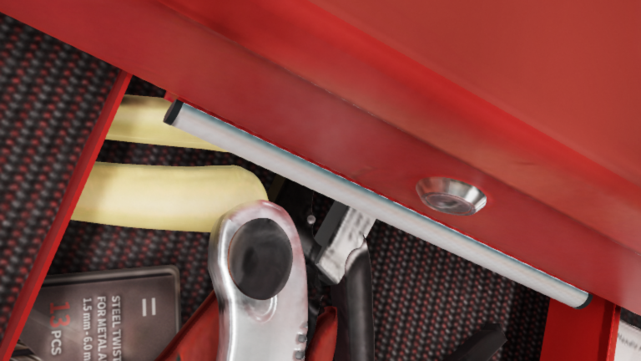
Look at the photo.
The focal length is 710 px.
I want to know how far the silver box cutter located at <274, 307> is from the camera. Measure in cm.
25.3
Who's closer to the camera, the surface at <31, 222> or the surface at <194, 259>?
surface at <31, 222>
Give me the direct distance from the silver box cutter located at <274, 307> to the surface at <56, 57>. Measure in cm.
11.2
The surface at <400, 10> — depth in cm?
15.3
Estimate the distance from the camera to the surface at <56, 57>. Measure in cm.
23.1
